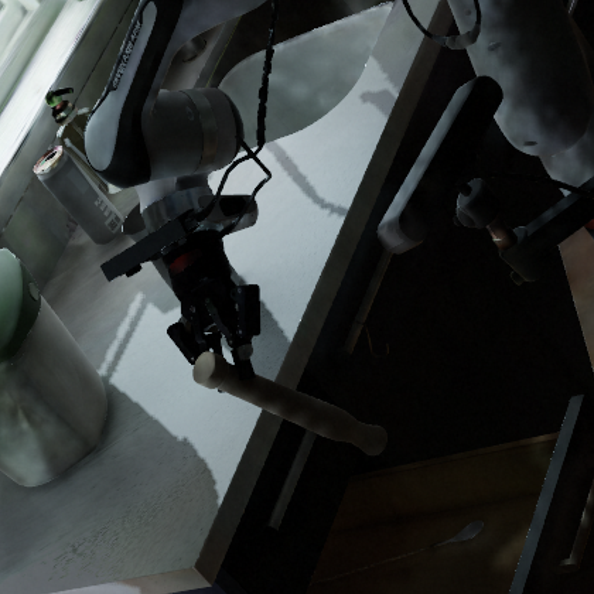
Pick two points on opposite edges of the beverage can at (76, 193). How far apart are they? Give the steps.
Real size ≈ 16.2 cm
Edges: (43, 154), (114, 237)
Size in the image = √((114 - 43)² + (237 - 154)²) = 109 px
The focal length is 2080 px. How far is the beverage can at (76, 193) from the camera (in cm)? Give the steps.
Depth = focal length × real size / size in the image = 2080 × 16.2 / 109 = 309.1 cm
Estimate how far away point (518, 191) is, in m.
3.095
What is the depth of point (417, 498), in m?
2.715
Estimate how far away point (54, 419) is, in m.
2.693
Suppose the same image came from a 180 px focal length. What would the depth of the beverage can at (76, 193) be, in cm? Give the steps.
Depth = focal length × real size / size in the image = 180 × 16.2 / 109 = 26.8 cm
